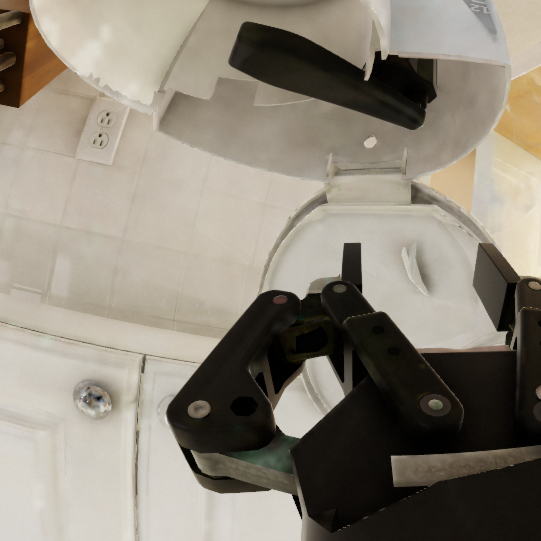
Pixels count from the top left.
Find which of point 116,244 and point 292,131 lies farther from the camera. Of point 116,244 and point 292,131, the camera is farther from point 116,244.
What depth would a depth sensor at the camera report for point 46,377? The range from the camera to point 46,377 is 30.8 cm.
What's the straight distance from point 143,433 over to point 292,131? The distance from point 143,433 to point 292,131 is 28.6 cm.
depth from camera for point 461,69 In this image, the depth of point 461,69 is roughly 18.3 cm.
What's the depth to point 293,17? From the lens, point 293,17 is about 20.1 cm away.
